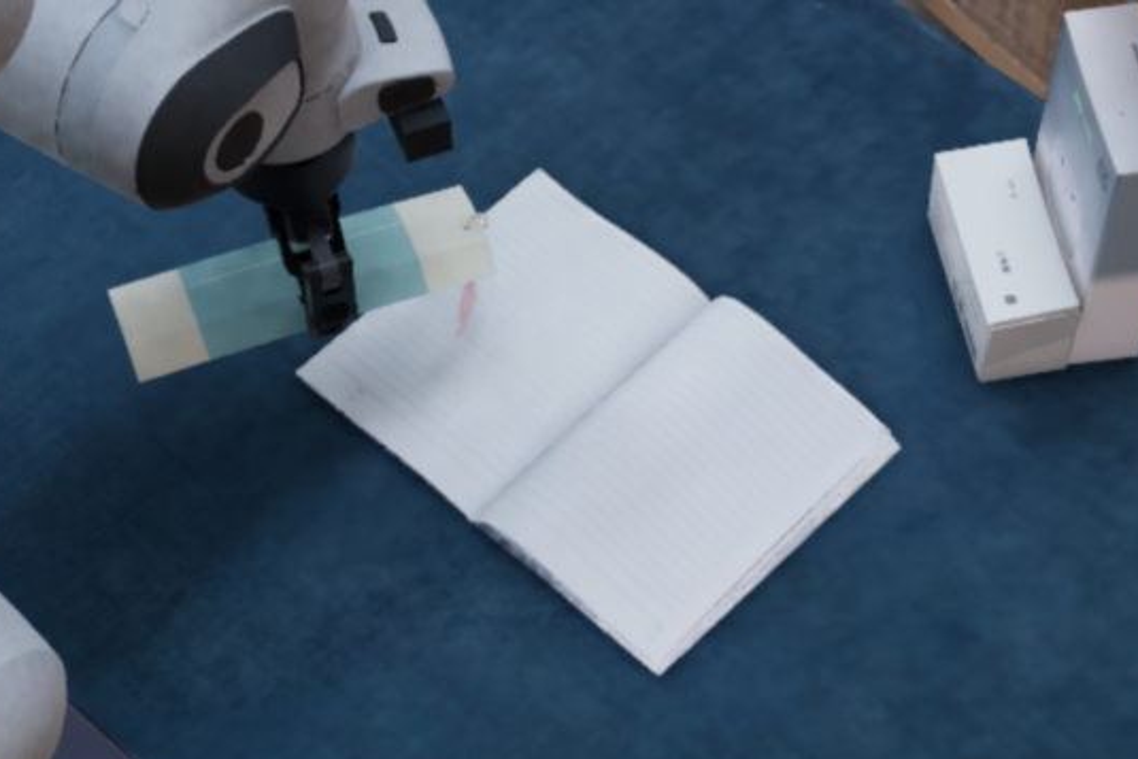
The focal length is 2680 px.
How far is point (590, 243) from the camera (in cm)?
166.2
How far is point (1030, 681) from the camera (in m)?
1.507
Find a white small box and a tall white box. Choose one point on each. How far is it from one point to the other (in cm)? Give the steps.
White small box: pixel (1015, 315), depth ≈ 156.3 cm
Tall white box: pixel (1113, 105), depth ≈ 148.8 cm
Gap in the image plane ≈ 12.1 cm
Depth gap = 156.3 - 148.8 = 7.5 cm
Straight-line distance = √(gap in the image plane² + depth gap²) = √(12.1² + 7.5²) = 14.2 cm
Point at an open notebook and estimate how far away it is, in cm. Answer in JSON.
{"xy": [662, 511], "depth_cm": 155.1}
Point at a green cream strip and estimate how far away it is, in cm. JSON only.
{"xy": [249, 277], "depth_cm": 151.0}
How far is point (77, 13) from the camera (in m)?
1.219
